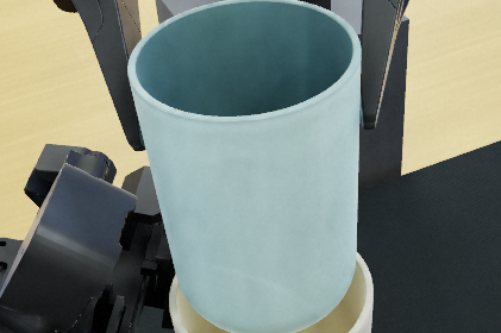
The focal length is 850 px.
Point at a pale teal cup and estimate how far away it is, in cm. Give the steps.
Position in the image: (231, 165)
Endpoints: (149, 164), (358, 169)
Size in the image = √((358 - 149)² + (169 - 164)²) = 209 px
True size ≈ 6.5 cm
Depth = focal length · true size / size in the image = 850 · 6.5 / 209 = 26.4 cm
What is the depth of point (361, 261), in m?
0.33
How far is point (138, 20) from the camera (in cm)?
30.8
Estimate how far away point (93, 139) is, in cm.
192.3
